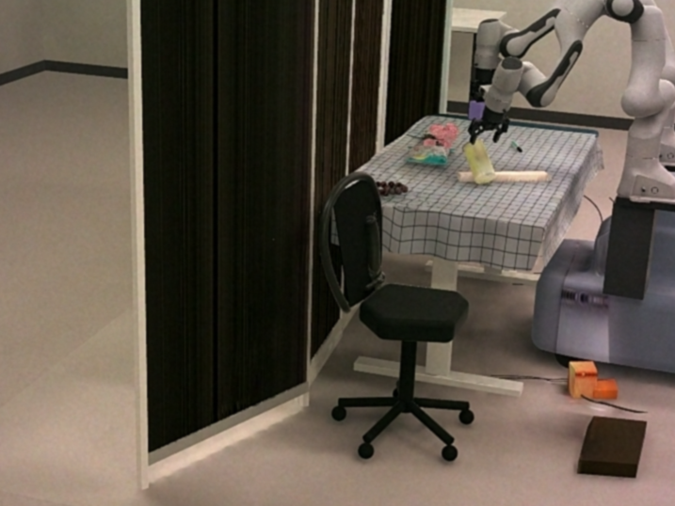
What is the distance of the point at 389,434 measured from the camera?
12.805ft

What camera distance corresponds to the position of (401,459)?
375.0 cm

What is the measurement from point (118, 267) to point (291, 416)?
1554 millimetres

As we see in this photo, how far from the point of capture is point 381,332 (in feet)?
11.876

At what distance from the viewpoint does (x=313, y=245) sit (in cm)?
406.9

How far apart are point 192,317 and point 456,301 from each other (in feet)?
2.702

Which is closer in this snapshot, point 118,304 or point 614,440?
point 614,440

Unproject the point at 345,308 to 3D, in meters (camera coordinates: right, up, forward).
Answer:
(0.025, -0.165, 3.636)

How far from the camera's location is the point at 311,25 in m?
3.642

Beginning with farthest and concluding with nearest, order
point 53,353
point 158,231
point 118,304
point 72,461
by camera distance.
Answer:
point 118,304, point 53,353, point 72,461, point 158,231

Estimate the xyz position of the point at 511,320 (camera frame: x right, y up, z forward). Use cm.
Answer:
(69.6, -26.9, 484.4)

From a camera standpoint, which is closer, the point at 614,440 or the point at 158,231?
the point at 158,231

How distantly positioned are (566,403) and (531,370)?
0.271m

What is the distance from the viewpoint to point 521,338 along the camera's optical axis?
15.347 ft

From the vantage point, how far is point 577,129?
510.1cm

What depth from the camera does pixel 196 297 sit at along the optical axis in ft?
11.596

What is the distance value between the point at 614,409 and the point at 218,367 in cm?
138.7
